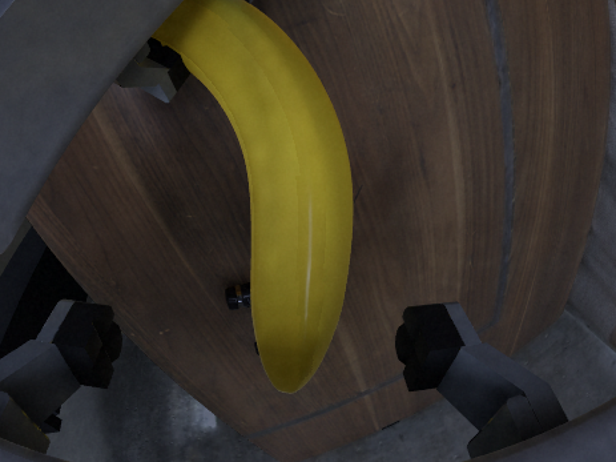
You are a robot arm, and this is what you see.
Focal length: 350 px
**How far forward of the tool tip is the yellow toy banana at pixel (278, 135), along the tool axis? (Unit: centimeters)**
Around 3.4 cm.

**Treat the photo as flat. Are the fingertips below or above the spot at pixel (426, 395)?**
Above.

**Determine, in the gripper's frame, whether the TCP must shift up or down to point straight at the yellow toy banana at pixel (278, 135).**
Up.

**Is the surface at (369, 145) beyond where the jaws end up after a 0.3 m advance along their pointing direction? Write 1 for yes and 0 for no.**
0

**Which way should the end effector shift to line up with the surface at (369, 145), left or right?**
Right.

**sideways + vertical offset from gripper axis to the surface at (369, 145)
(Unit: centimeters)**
Right 9.2 cm, down 2.6 cm.

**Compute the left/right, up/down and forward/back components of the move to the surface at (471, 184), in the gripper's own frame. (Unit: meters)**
Right 0.228 m, down 0.074 m, forward 0.246 m.

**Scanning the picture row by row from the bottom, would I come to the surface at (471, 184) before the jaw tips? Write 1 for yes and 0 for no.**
0.

